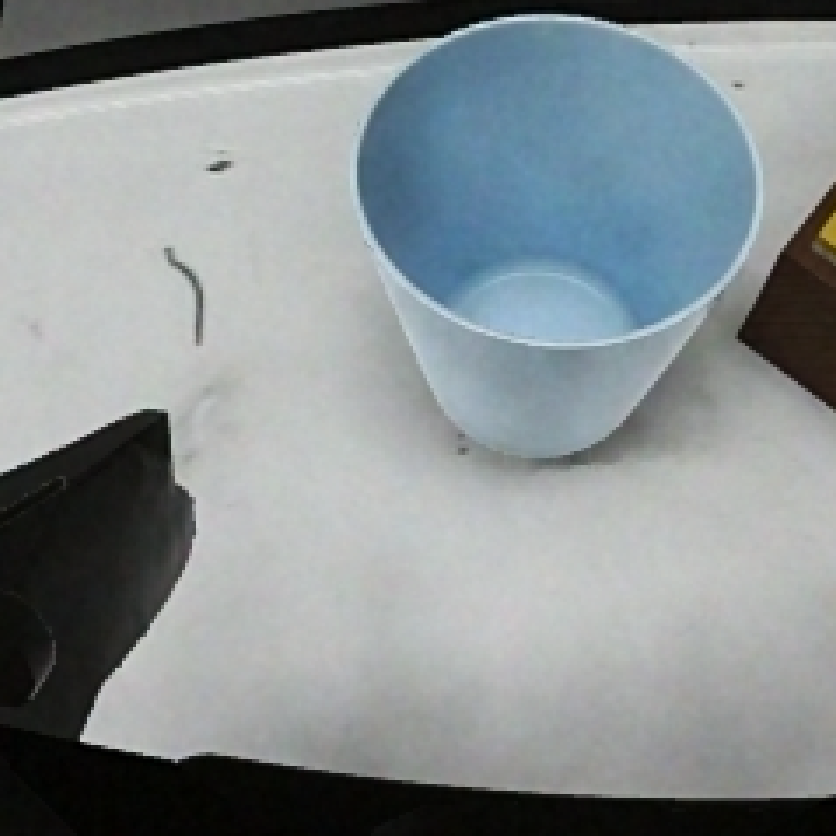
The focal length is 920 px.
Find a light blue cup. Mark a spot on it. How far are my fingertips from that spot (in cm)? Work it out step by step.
Where the fingertips would meet: pixel (549, 515), depth ≈ 12.2 cm
Light blue cup: pixel (543, 141), depth ≈ 20.8 cm
Forward = object depth - fingertip depth = 20.8 - 12.2 = 8.6 cm
Right of the fingertips ≈ 0.2 cm
Down from the fingertips ≈ -6.8 cm
Straight-line distance = √(forward² + right² + down²) = √(8.6² + 0.2² + (-6.8)²) = 11.0 cm
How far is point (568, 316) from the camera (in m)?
0.238
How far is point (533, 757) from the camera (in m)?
0.191
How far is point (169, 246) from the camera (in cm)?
25.0
